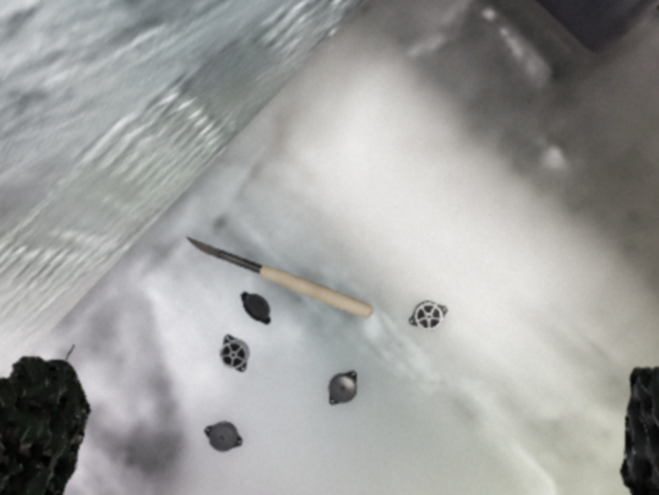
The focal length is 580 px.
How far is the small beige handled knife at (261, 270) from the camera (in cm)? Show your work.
Actual span ≈ 12.7 cm
Edge pixels: (194, 245), (373, 312)
Apparent span = √((373 − 194)² + (312 − 245)²) = 191 px
Depth = focal length × actual span ÷ apparent span = 580 × 12.7 ÷ 191 = 38.6 cm
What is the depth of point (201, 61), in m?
0.278
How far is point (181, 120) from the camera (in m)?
0.310
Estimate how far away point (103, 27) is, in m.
0.206
